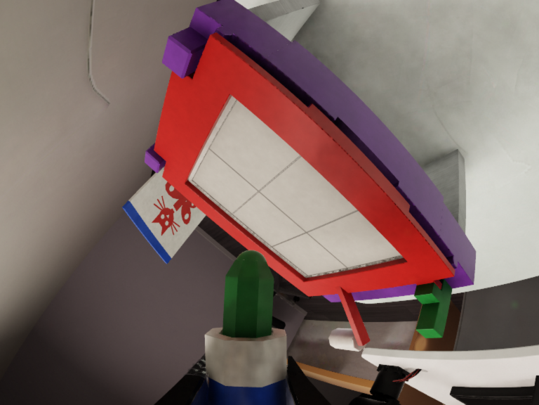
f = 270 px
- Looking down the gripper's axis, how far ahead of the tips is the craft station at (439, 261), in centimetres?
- 2.4 cm
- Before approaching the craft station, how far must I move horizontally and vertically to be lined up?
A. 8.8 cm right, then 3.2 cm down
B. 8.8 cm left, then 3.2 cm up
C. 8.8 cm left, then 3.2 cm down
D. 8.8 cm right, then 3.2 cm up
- D.
